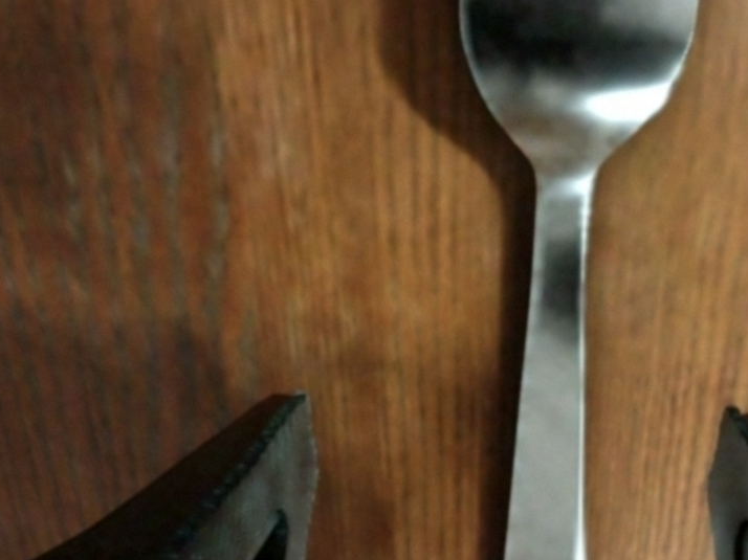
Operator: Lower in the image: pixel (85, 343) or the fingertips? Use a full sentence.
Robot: The fingertips are lower in the image.
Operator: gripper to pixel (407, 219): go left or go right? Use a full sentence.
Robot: Relative to the gripper, pixel (407, 219) is on the left.
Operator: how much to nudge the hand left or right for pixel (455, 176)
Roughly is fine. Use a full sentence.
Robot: The left-right offset of pixel (455, 176) with respect to the end effector is 1 cm left.
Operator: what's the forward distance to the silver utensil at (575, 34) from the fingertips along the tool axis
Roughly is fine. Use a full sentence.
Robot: In the pointing direction, the distance still to close between the jaws and the silver utensil is 2 cm.
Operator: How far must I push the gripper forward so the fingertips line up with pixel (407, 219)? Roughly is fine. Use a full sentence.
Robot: The axial distance from the jaws to pixel (407, 219) is 3 cm.
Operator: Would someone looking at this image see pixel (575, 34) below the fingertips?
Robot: No.
